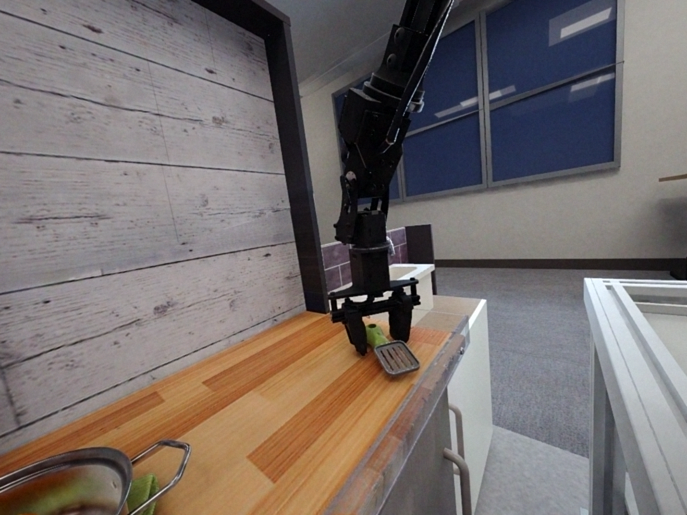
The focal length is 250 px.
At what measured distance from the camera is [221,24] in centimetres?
32.6

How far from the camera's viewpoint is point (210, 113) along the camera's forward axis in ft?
1.033

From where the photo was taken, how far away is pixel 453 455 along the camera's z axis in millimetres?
279

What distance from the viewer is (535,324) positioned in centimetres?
143.4

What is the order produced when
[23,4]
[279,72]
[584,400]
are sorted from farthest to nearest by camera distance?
[584,400]
[279,72]
[23,4]

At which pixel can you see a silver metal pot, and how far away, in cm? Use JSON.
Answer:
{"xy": [90, 485], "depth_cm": 13.5}

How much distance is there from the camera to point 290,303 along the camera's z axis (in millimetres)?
408

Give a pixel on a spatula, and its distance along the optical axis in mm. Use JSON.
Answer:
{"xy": [372, 330], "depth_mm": 284}

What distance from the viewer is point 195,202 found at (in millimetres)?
300

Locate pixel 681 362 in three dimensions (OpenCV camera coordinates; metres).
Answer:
(0.349, 0.108, 0.262)

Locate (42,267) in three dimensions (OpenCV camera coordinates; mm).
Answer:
(-249, 8, 210)

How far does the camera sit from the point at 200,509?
0.447 ft

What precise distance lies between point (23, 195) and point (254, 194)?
207 mm

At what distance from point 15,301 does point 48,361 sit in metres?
0.055

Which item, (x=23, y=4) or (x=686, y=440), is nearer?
(x=686, y=440)

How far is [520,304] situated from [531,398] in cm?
99.2

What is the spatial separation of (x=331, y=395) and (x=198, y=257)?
219 millimetres

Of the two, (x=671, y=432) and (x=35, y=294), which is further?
(x=35, y=294)

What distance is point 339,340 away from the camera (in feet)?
1.019
